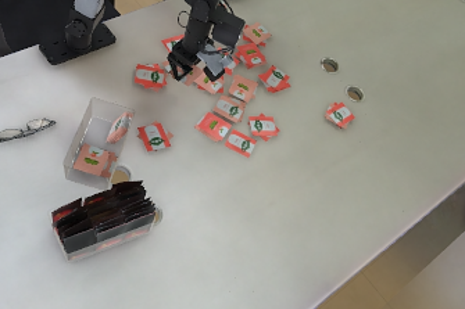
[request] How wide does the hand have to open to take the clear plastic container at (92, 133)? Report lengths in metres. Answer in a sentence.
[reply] The real width of the clear plastic container at (92, 133) is roughly 0.12 meters.
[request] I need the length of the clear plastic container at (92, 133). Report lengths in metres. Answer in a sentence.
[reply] Taking its longest dimension, the clear plastic container at (92, 133) measures about 0.22 meters.
